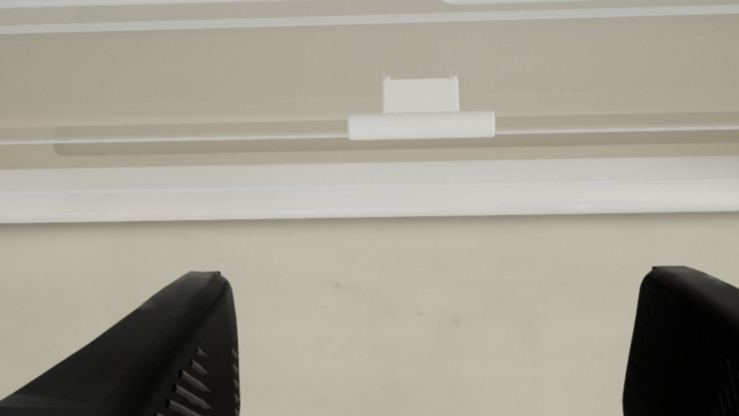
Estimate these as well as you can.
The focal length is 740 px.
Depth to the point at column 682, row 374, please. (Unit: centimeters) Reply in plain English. Along the camera's viewing axis, the point at column 682, row 374 is 7.5 cm out.
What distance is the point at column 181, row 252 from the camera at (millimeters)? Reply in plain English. The range from the camera to the point at column 181, row 252 is 257 mm.
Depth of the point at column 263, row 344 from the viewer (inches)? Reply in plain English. The point at column 263, row 344 appears at a camera distance of 9.6 in.
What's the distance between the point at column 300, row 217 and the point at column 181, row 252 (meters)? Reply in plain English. distance from the point at column 300, row 217 to the point at column 181, row 252 is roughly 0.043 m
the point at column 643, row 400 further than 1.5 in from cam yes
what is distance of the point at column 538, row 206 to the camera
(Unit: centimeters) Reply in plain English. The z-distance from the camera to the point at column 538, row 206 is 24.6 cm.
